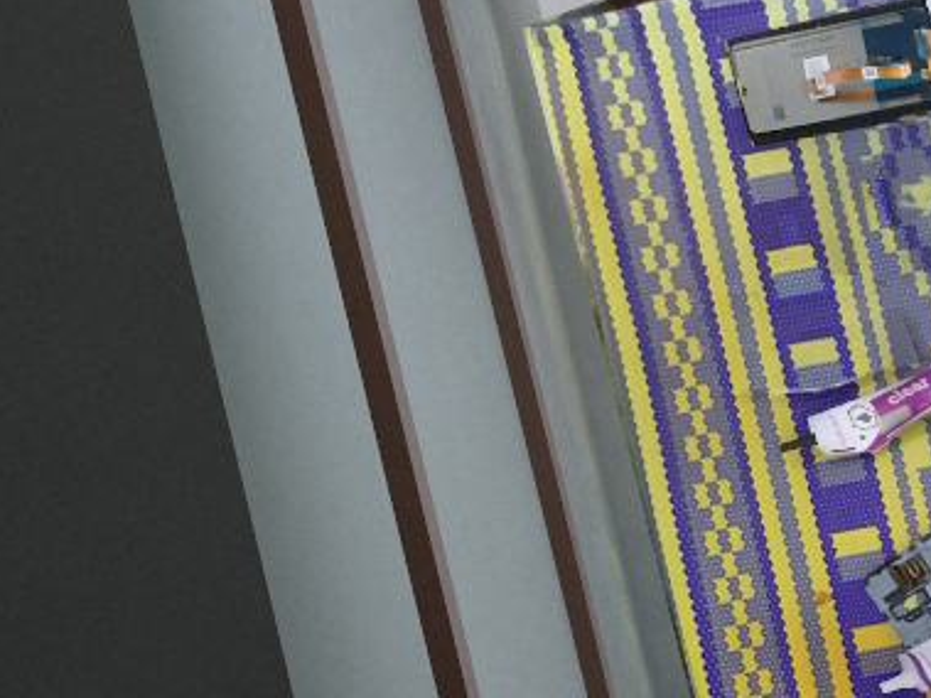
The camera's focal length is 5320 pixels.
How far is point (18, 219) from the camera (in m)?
5.124
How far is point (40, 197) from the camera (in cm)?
512.4
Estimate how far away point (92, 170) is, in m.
5.123
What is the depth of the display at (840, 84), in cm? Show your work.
Actual span ≈ 6.9 cm
Opposite edges: (829, 32), (847, 114)
Span in the image = √((847 - 829)² + (114 - 32)²) = 84 px
Distance = focal length · actual span / span in the image = 5320 · 6.9 / 84 = 437.0 cm
